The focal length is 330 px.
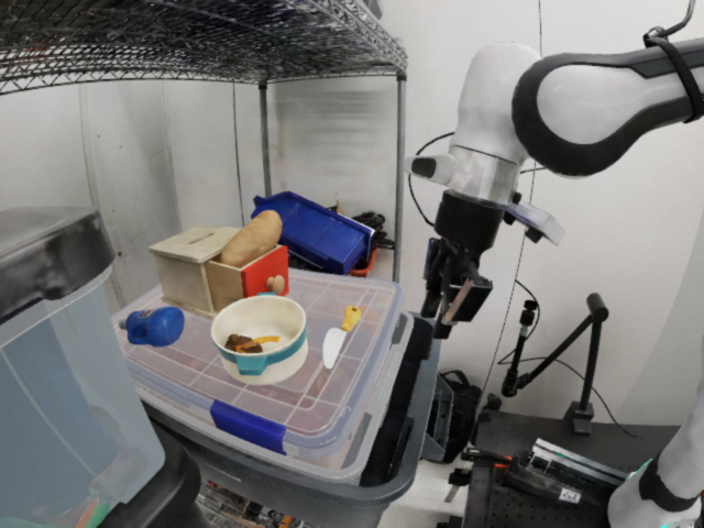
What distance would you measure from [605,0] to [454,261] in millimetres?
1131

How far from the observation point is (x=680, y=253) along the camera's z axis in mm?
814

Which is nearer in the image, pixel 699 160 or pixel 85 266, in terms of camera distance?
pixel 85 266

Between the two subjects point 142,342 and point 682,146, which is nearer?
point 142,342

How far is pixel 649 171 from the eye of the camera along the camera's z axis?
77.1 centimetres

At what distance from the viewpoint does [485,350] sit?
124.6 cm

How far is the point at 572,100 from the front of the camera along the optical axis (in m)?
0.172

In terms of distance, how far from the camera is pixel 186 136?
128.1 centimetres

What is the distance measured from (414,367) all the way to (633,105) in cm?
62.8

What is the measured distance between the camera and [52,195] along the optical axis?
81.5 cm

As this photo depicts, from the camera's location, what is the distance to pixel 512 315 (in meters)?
1.150

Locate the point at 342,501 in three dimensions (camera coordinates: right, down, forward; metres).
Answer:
(-0.011, 0.274, 0.313)

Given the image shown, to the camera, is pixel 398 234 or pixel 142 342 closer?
pixel 142 342

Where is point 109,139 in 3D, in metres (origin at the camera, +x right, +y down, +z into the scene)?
(-0.977, -0.503, 1.012)

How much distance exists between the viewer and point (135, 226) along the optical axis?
4.060 ft

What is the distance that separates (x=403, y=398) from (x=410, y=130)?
80.9cm

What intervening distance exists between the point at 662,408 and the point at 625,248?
1.036 meters
